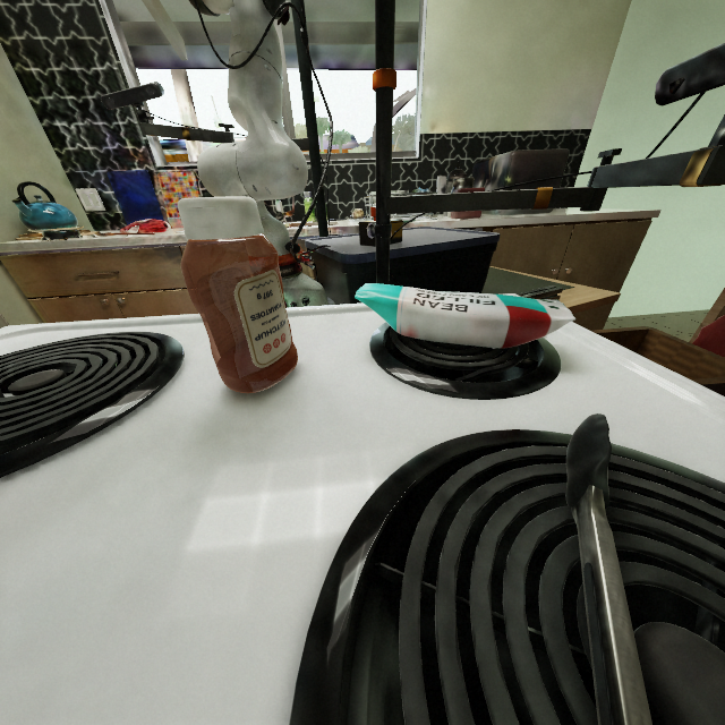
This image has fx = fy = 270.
Between pixel column 665, row 165 and the cabinet drawer located at column 78, row 274, how far is it? Answer in a sentence.
From the cabinet drawer located at column 78, row 274 to pixel column 665, row 165 it is 194.8 centimetres.
What's the spatial distance between the ketchup bottle located at column 241, row 286 and the food packet located at column 443, row 310? Answer in a sentence.
Going straight from the ketchup bottle located at column 241, row 286 to the food packet located at column 443, row 310 covers 17.3 centimetres.
Is the ketchup bottle located at column 241, row 286 out past 30 centimetres from the camera?
no
What's the depth of the blue cutting board located at column 142, row 202 in this frame? Answer in a sentence.
Measured from the camera, the blue cutting board located at column 142, row 202 is 167.4 centimetres away.
From the viewpoint of this shot, is pixel column 665, row 165 under 10 centimetres away?
no
